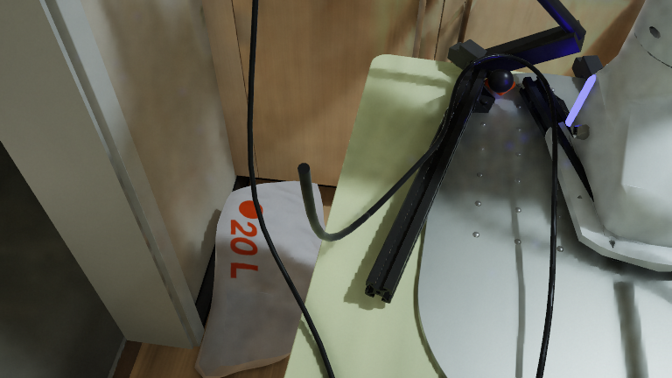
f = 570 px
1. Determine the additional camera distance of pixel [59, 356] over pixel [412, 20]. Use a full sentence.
Compared with pixel [412, 20], pixel [59, 356] is farther from the lens by 23.4 centimeters.
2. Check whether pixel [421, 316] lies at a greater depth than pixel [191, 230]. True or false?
False
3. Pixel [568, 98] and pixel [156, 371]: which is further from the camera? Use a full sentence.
Between pixel [568, 98] and pixel [156, 371], the more distant from the lens is pixel [156, 371].
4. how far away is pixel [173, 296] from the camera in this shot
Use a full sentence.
Measured from the camera, pixel [173, 296] is 116.5 centimeters away.
